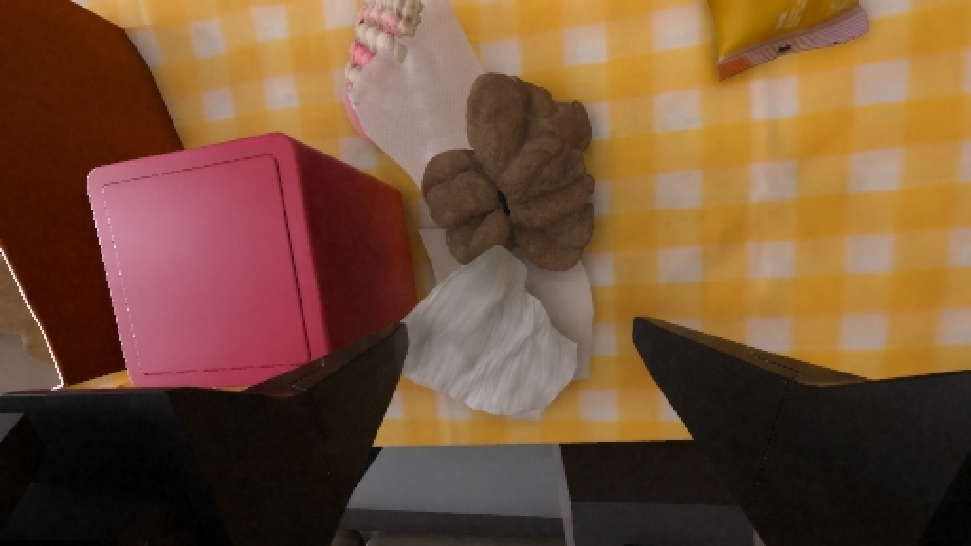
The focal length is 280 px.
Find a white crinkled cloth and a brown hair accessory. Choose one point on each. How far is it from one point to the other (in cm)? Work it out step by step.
White crinkled cloth: pixel (463, 347), depth ≈ 18.6 cm
Brown hair accessory: pixel (528, 158), depth ≈ 16.7 cm
Difference in the image plane ≈ 12.4 cm
Depth difference = 18.6 - 16.7 = 1.9 cm
Straight-line distance = √(difference in the image plane² + depth difference²) = √(12.4² + 1.9²) = 12.5 cm
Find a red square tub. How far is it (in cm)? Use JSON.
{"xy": [370, 275], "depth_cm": 17.2}
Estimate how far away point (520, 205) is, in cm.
17.8
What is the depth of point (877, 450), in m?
0.044
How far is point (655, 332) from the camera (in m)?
0.092
